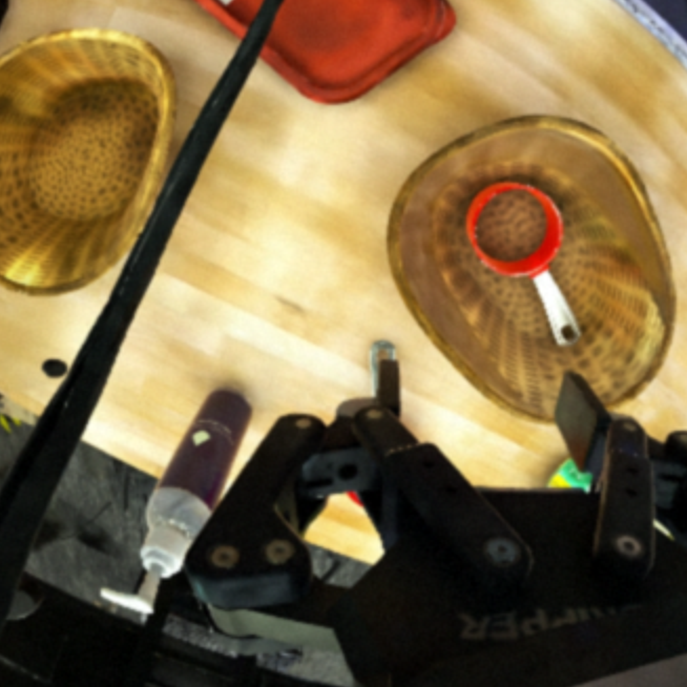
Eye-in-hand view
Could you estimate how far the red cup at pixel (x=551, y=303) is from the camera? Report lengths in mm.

I'd say 295 mm.

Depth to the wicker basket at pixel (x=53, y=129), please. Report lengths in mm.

292 mm.

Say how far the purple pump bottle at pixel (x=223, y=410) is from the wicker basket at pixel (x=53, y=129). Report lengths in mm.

Roughly 283 mm.

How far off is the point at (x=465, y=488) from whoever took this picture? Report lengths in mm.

83 mm or so.

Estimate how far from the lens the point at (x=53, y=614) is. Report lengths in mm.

I'd estimate 839 mm.

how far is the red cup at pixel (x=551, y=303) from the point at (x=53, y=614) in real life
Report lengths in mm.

It comes to 1267 mm.

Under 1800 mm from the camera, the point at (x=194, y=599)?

Yep.

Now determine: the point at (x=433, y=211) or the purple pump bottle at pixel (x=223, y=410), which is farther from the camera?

Looks like the purple pump bottle at pixel (x=223, y=410).

